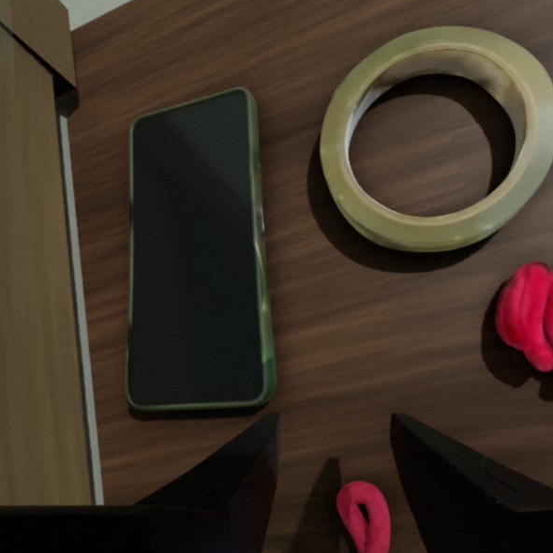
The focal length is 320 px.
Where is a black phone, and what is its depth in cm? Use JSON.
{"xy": [181, 312], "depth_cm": 16.1}
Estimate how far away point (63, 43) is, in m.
0.20
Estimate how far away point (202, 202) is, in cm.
16.6
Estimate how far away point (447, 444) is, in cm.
7.9
